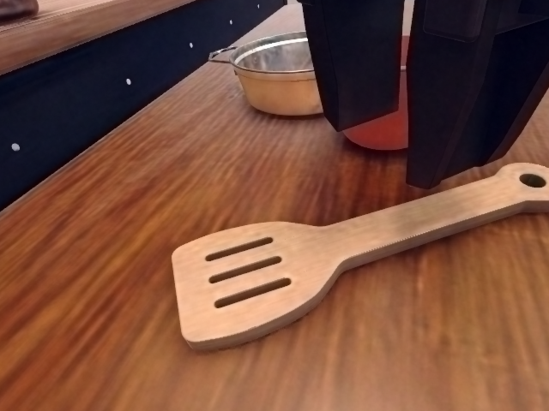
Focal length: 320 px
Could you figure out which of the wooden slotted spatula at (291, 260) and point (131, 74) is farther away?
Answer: point (131, 74)
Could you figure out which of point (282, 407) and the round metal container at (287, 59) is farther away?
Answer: the round metal container at (287, 59)
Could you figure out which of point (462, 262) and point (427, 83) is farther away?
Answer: point (462, 262)
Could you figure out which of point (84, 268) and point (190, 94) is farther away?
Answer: point (190, 94)
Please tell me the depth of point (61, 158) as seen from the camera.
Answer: approx. 40.3 cm
